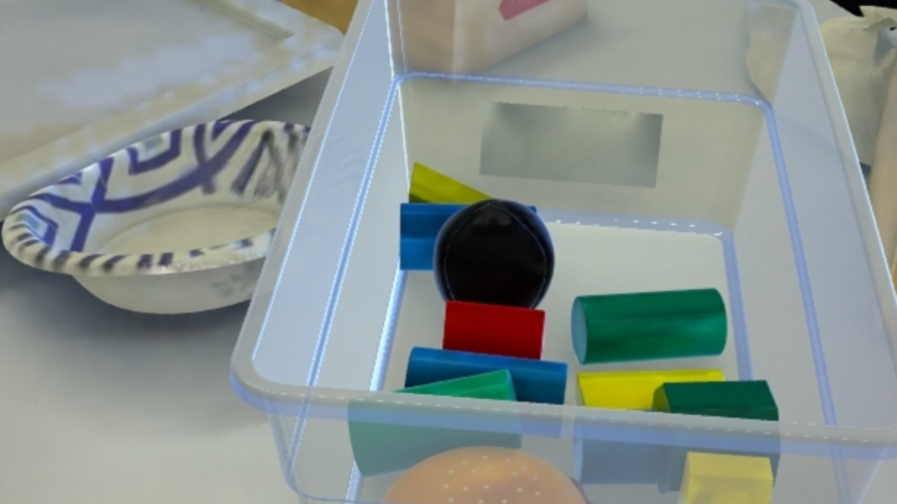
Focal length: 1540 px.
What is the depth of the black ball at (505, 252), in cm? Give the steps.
True size ≈ 5.0 cm
Edge pixels: (434, 248), (555, 256)
Apparent size = √((555 − 434)² + (256 − 248)²) = 121 px
Depth = focal length × true size ÷ apparent size = 1540 × 5.0 ÷ 121 = 63.6 cm
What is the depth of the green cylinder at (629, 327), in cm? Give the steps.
True size ≈ 6.4 cm
Edge pixels: (571, 331), (727, 321)
Apparent size = √((727 − 571)² + (331 − 321)²) = 156 px
Depth = focal length × true size ÷ apparent size = 1540 × 6.4 ÷ 156 = 63.2 cm
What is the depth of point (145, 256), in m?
0.586
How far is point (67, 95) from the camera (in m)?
0.739
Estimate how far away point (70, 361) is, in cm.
62.0
